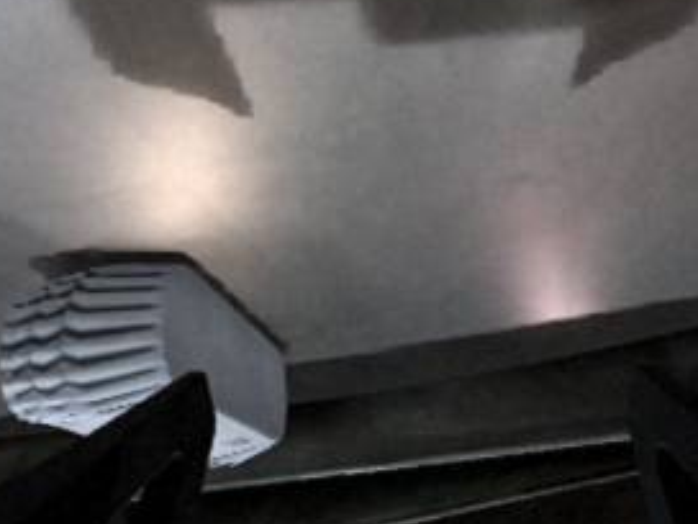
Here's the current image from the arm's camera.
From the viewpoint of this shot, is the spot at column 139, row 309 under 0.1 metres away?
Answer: no
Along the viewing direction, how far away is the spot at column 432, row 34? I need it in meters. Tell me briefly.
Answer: Around 0.129 metres.
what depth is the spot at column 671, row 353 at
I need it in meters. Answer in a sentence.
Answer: That's 0.291 metres.
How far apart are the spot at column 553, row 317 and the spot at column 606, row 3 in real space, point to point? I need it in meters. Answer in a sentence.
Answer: The distance is about 0.220 metres.
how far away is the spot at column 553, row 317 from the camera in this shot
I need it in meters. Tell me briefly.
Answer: Estimated at 0.313 metres.
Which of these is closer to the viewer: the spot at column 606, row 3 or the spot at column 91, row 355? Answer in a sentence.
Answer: Pretty sure it's the spot at column 606, row 3.
